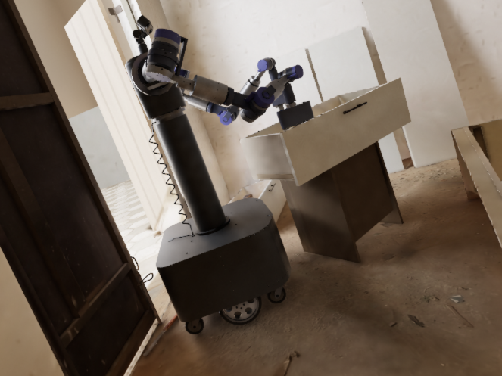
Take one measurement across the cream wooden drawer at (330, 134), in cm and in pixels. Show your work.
Actual size ~ 88.1 cm
Edges: (250, 171), (406, 100)
Size in the image = sqrt((406 - 250)**2 + (171 - 100)**2) = 171 px
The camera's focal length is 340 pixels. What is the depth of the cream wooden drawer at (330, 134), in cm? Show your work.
Depth = focal length * actual size / size in the image = 340 * 88.1 / 171 = 175.2 cm
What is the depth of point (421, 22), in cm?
250.9
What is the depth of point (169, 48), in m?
1.16
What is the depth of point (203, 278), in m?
1.49
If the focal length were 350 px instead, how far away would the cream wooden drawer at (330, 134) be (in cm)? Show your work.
Depth = focal length * actual size / size in the image = 350 * 88.1 / 171 = 180.3 cm
